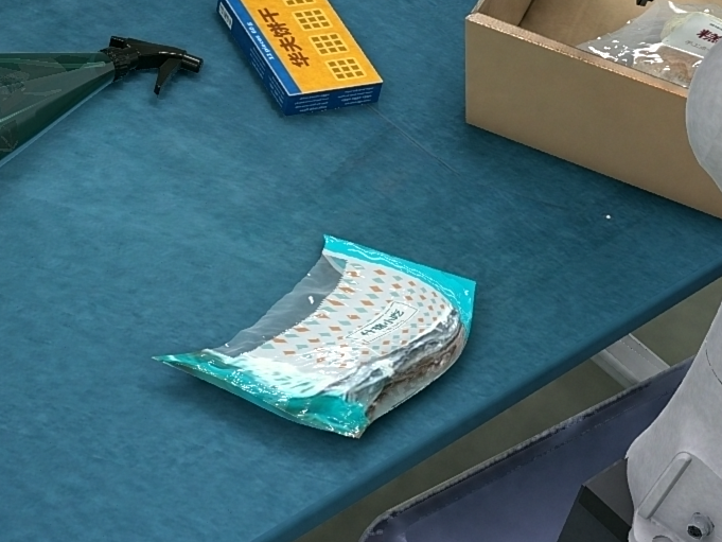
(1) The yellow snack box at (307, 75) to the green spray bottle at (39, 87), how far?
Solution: approximately 26 cm
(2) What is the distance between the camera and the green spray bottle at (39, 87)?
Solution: approximately 137 cm
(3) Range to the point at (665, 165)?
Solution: approximately 151 cm
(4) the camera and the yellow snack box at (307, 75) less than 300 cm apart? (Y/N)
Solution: Y
